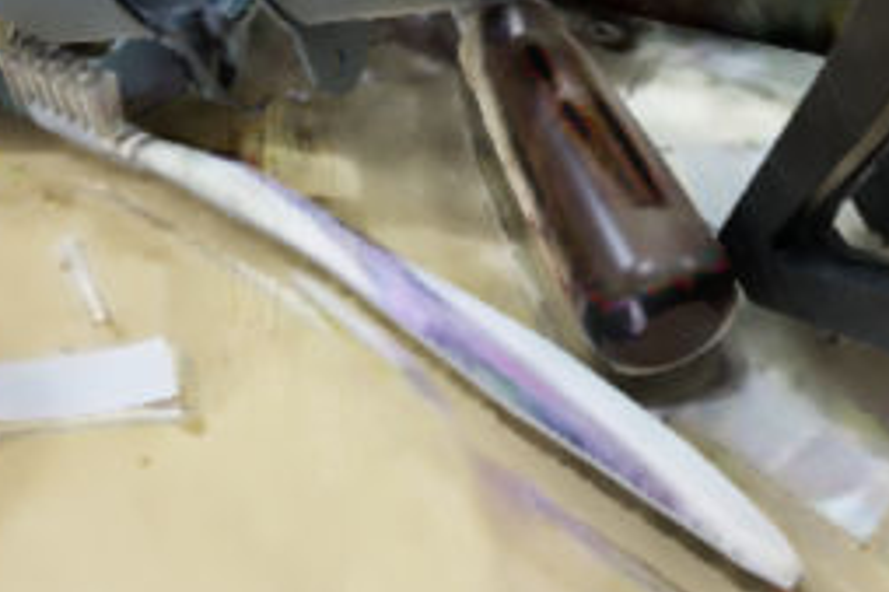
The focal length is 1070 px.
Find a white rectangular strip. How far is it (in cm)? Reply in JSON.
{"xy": [1, 394], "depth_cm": 15.5}
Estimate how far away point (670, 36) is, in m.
0.187
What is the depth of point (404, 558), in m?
0.138
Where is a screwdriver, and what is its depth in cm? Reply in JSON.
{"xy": [642, 285], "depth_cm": 13.2}
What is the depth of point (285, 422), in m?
0.150
